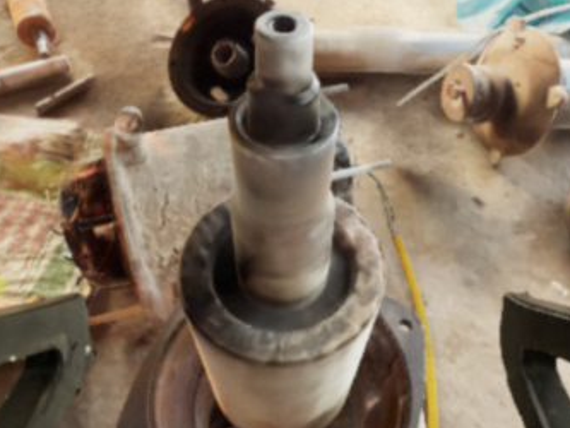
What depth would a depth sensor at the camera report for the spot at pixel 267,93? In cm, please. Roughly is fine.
Around 15 centimeters.
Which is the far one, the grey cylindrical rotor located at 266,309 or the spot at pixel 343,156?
The spot at pixel 343,156.
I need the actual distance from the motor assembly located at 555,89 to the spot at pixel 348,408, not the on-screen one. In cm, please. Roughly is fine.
Around 64 centimeters.
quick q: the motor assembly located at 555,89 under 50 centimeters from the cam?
No.
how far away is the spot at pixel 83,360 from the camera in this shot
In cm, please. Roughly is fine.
Around 11 centimeters.
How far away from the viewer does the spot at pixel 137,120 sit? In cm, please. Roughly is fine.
Around 59 centimeters.
